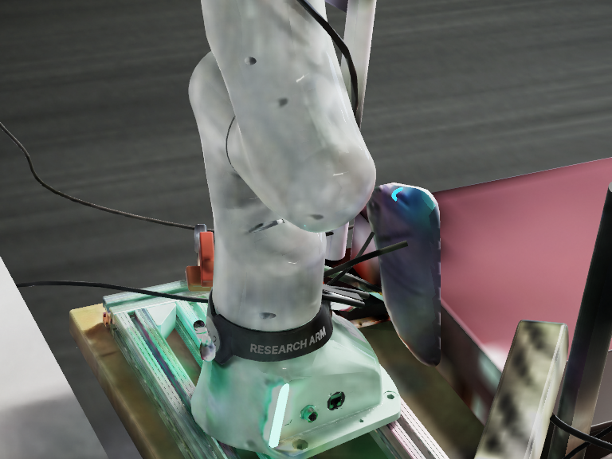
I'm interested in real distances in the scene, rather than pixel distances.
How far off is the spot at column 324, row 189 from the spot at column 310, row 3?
0.5 ft
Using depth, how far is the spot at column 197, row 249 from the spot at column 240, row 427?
1.2 ft
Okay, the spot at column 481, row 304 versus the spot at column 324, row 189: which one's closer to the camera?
the spot at column 324, row 189
